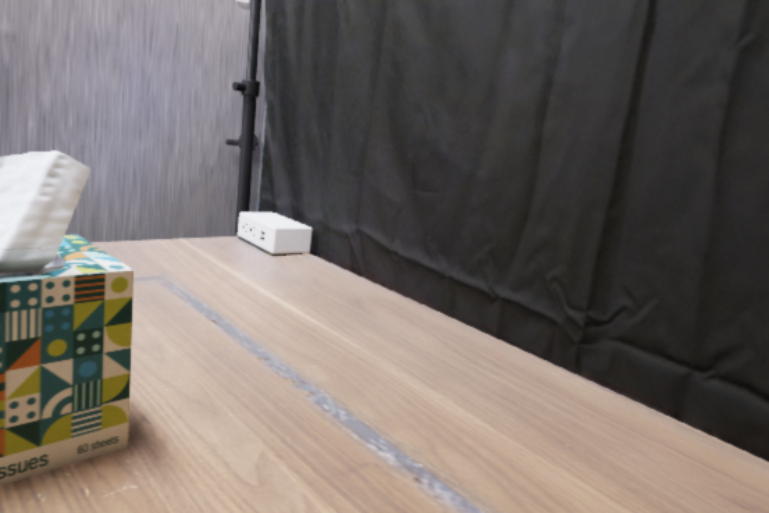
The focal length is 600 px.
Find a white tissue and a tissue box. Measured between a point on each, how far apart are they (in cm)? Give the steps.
White tissue: pixel (20, 218), depth ≈ 36.2 cm
Tissue box: pixel (60, 362), depth ≈ 37.4 cm
Offset across the image ≈ 9.1 cm
Depth offset = 37.4 − 36.2 = 1.2 cm
Straight-line distance = √(offset across the image² + depth offset²) = √(9.1² + 1.2²) = 9.2 cm
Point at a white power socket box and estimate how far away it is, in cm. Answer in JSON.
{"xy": [270, 230], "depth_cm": 98.1}
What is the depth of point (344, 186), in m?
0.954
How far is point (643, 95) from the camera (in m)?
0.571
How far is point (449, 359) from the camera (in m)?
0.631
